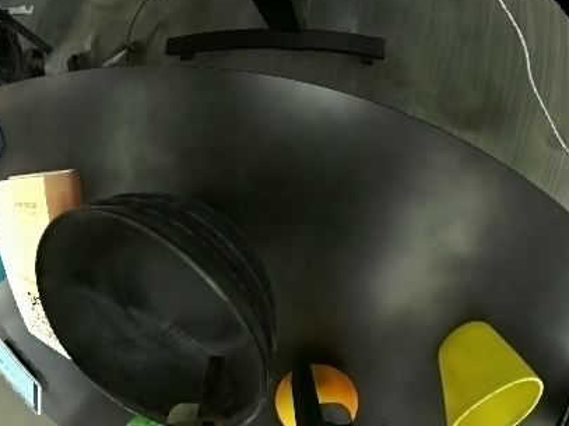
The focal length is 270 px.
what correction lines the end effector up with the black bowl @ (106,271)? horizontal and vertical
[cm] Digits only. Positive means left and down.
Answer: (11.8, -1.5)
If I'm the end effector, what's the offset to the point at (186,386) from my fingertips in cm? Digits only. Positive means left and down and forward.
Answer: (5.7, 7.1, 4.3)
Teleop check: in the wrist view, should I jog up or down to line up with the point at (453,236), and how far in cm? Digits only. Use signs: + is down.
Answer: -5.0
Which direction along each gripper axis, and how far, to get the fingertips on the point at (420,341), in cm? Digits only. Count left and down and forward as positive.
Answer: (-13.7, 4.4, 5.6)
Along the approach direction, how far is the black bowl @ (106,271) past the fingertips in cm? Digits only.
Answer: 7.3
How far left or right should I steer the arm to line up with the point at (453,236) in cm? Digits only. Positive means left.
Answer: -13.8
